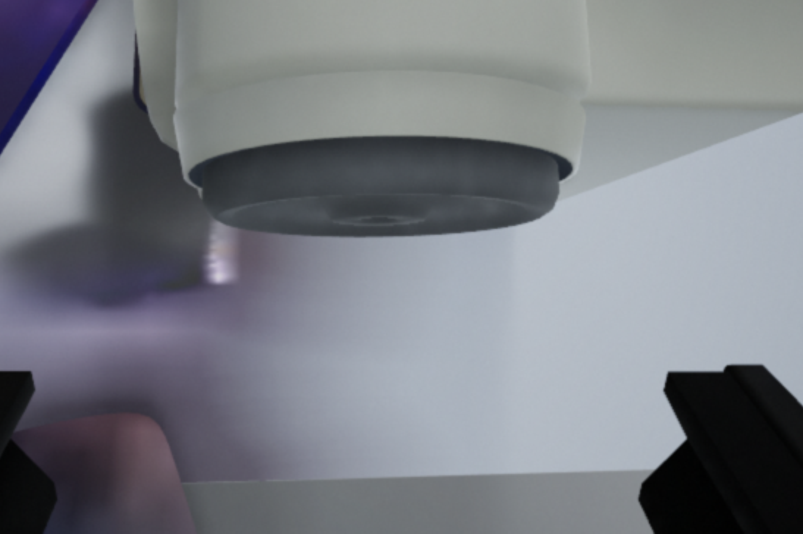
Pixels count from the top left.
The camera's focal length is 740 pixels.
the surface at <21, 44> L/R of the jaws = left
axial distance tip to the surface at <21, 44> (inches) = 9.5
